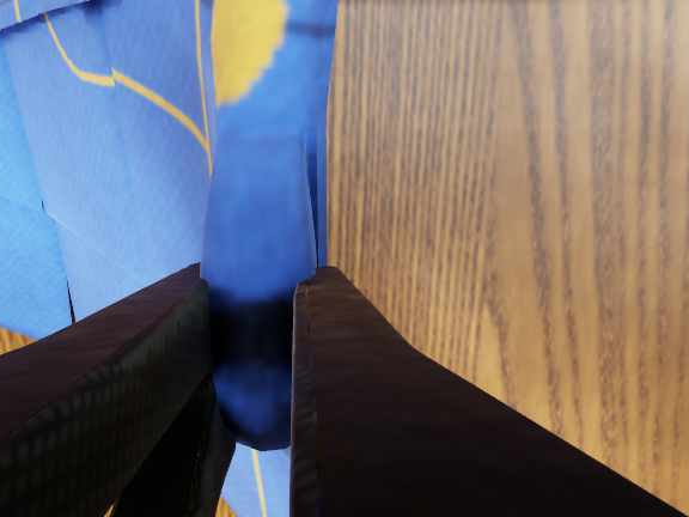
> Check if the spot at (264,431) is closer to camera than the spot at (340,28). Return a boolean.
True
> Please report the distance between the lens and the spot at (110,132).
0.16 meters.
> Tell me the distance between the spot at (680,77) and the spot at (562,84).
0.04 meters.
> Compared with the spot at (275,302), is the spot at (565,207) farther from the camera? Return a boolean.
True
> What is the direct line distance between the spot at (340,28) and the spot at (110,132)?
0.10 meters.
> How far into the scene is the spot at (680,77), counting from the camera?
0.21 meters.
